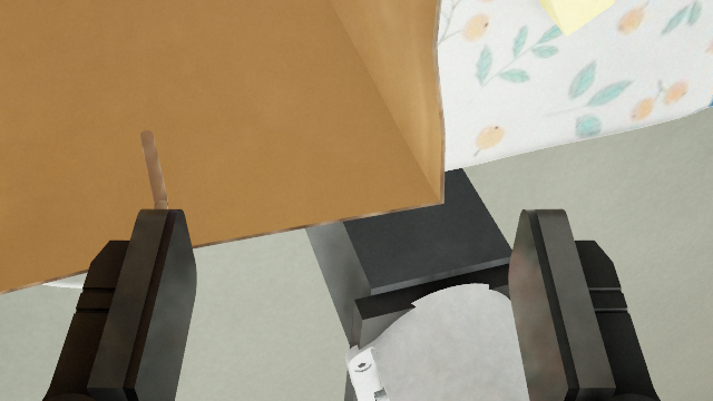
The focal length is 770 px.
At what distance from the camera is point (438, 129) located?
17.2cm

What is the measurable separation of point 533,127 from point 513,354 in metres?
0.201

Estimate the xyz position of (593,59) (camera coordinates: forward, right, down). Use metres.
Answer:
(0.548, 0.169, -0.100)

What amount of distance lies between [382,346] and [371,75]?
49.0 centimetres

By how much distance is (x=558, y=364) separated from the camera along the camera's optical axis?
11.1 centimetres

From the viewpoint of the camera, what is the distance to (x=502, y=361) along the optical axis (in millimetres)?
642

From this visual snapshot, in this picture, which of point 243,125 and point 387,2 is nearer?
point 387,2

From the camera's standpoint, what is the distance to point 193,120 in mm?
215

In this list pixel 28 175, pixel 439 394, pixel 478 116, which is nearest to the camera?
pixel 28 175

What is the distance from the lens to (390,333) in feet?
2.214

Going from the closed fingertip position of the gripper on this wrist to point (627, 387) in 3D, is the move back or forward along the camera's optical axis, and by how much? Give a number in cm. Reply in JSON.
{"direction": "back", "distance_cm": 2.8}

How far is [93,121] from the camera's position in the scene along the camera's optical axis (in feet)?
0.719

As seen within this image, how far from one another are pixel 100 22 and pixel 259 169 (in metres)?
0.093

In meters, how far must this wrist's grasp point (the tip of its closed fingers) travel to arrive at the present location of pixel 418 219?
0.590

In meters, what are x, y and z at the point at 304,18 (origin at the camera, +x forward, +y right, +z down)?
(0.241, -0.016, -0.057)

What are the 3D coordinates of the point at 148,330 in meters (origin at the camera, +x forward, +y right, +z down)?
(0.113, -0.031, 0.019)

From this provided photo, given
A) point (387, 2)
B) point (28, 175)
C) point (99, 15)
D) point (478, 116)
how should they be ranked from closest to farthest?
1. point (387, 2)
2. point (28, 175)
3. point (99, 15)
4. point (478, 116)

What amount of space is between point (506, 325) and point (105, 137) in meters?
0.520

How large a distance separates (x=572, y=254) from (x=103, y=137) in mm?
140

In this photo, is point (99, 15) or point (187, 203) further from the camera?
point (99, 15)

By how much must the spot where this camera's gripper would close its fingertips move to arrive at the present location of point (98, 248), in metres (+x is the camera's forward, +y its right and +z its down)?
(0.032, -0.057, 0.002)

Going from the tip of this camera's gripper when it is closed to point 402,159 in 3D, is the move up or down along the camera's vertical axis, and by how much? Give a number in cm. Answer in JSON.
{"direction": "up", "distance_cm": 1.9}

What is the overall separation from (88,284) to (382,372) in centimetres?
56.7

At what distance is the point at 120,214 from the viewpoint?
18.1 centimetres

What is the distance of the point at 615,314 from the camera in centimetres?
12.0

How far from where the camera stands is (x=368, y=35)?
0.670ft

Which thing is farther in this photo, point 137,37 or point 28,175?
point 137,37
